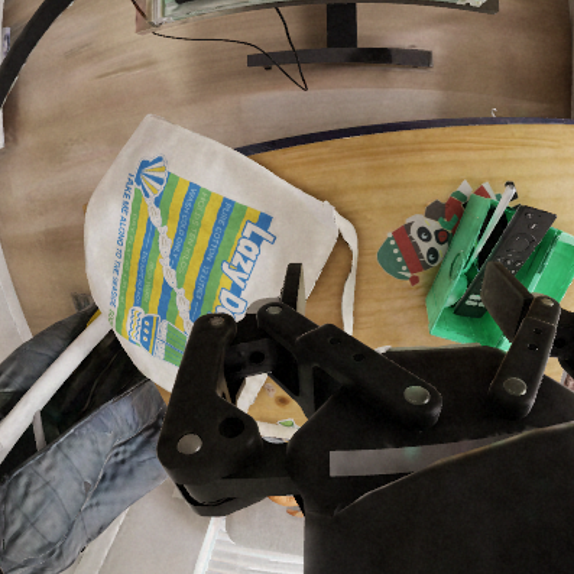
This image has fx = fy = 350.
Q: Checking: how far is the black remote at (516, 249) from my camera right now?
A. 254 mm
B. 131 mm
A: A. 254 mm
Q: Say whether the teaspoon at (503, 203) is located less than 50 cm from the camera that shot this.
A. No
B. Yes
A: B. Yes
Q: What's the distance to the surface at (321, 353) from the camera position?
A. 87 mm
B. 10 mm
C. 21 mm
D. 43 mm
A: A. 87 mm
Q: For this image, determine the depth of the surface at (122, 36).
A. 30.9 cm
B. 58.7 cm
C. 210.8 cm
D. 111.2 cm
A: D. 111.2 cm
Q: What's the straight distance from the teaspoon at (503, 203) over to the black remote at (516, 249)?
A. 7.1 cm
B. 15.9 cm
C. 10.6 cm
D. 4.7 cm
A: D. 4.7 cm
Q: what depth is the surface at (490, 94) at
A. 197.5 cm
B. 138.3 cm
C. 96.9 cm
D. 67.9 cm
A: C. 96.9 cm
